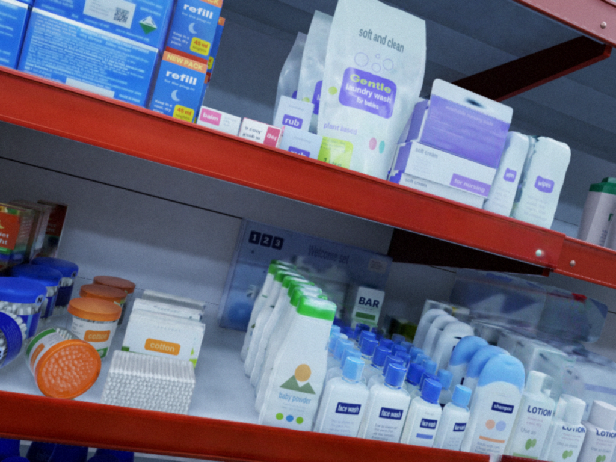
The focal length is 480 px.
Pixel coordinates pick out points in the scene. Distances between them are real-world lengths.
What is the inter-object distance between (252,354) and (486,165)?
439 millimetres

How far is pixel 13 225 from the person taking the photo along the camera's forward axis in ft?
2.264

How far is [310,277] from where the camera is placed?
1.009m

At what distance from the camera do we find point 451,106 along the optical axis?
1.947 ft

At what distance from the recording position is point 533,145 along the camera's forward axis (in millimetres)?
650

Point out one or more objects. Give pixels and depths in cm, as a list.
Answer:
- purple pad box (455,123): 59.9 cm
- white bottle (338,415): 59.7 cm

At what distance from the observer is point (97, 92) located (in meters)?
0.487

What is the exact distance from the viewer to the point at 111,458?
688 millimetres

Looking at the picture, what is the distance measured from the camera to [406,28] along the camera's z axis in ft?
2.035

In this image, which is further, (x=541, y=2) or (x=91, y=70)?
(x=541, y=2)

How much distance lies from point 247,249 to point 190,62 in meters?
0.508

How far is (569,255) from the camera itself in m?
0.664

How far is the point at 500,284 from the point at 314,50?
2.293ft

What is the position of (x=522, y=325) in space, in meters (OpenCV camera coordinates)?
(0.503, 0.222, 1.117)

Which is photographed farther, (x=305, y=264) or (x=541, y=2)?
(x=305, y=264)

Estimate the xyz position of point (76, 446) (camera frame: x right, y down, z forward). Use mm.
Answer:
(-337, 314, 693)

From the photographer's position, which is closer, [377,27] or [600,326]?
[377,27]

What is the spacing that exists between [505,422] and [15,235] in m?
0.749
